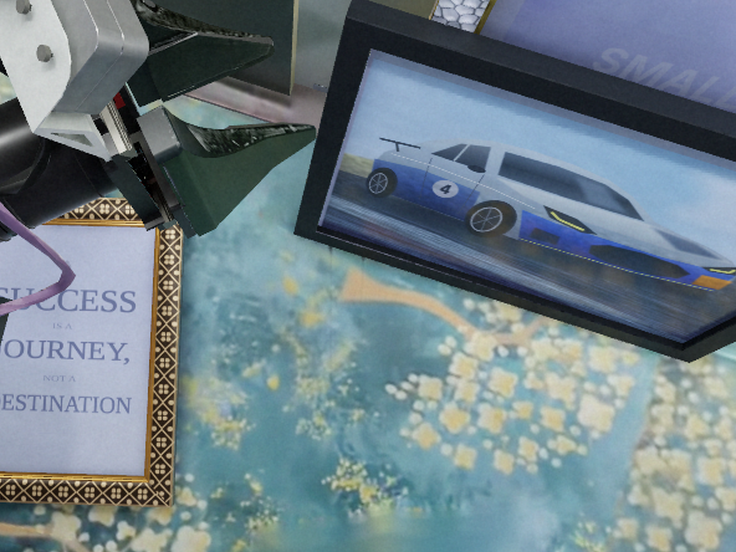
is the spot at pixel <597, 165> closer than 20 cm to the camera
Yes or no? no
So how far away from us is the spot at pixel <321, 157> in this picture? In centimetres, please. 47.6 cm
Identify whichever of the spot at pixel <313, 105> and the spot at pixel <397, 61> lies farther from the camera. the spot at pixel <313, 105>
